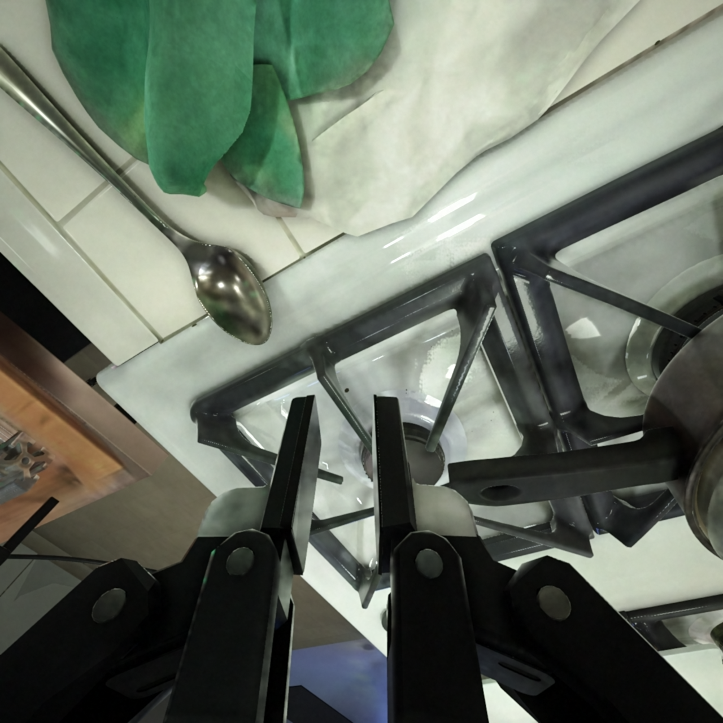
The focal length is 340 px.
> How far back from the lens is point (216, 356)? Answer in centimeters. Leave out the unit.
23.0
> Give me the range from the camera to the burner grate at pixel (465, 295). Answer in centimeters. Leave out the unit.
19.2
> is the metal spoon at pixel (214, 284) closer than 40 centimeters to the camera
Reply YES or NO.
YES
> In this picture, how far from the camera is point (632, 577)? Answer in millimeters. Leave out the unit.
321
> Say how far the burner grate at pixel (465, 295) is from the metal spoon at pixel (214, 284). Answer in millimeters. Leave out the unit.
142
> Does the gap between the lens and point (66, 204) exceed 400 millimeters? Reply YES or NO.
NO
